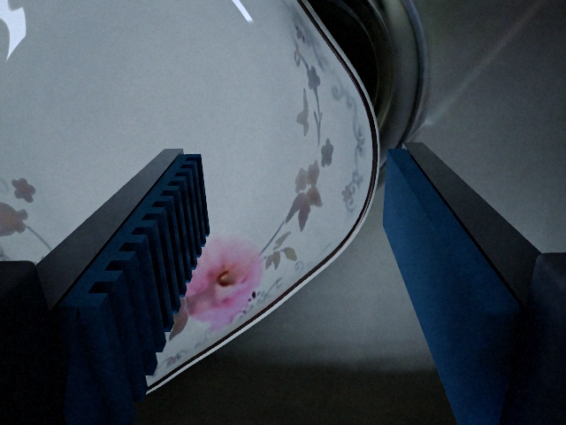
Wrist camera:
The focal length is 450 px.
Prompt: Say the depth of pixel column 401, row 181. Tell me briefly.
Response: 7.1cm from the camera.

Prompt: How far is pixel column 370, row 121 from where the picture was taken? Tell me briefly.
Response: 13.6cm from the camera.

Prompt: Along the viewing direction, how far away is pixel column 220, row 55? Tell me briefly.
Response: The camera is 18.0cm from pixel column 220, row 55.

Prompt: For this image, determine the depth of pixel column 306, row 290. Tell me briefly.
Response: 19.7cm.

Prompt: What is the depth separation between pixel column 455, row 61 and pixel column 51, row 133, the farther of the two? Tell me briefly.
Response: It's 5.0cm deeper.

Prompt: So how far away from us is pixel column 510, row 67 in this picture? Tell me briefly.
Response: Depth: 15.7cm.

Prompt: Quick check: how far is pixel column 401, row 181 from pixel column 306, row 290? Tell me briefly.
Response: About 13.2cm.

